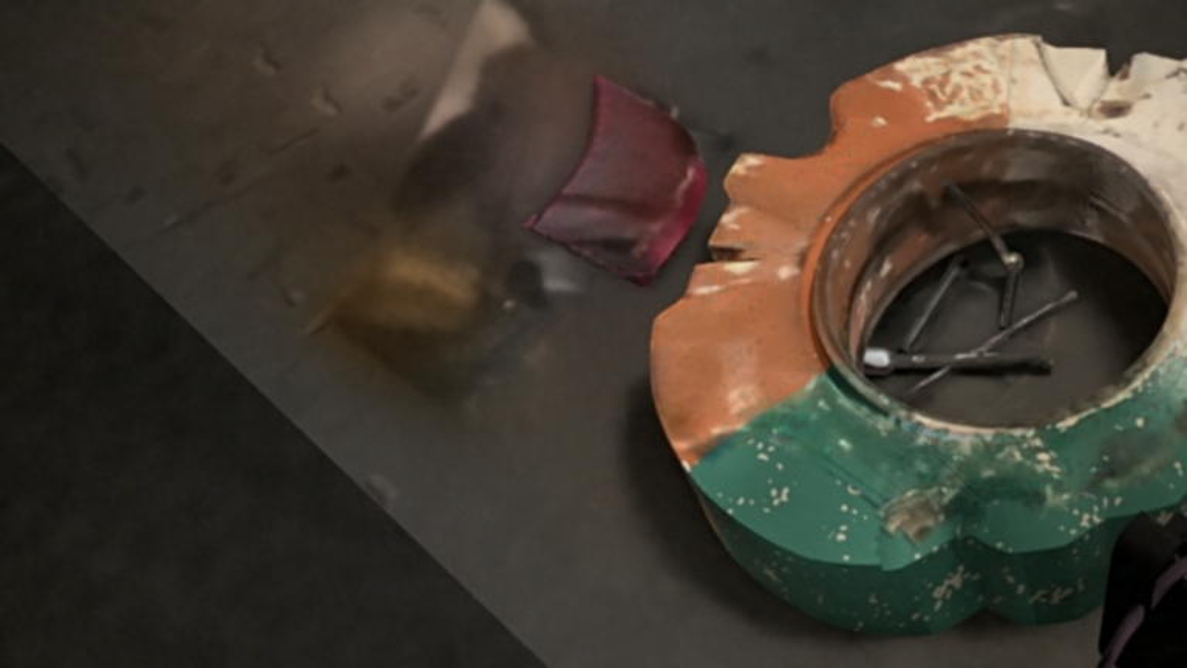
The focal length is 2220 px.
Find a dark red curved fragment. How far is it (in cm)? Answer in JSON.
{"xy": [643, 153], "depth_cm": 200.9}
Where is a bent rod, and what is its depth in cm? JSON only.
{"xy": [1013, 259], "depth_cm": 185.3}
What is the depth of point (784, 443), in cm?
168.6
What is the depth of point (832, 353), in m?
1.686
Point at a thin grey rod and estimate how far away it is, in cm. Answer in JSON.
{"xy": [986, 345], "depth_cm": 184.9}
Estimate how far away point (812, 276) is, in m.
1.758
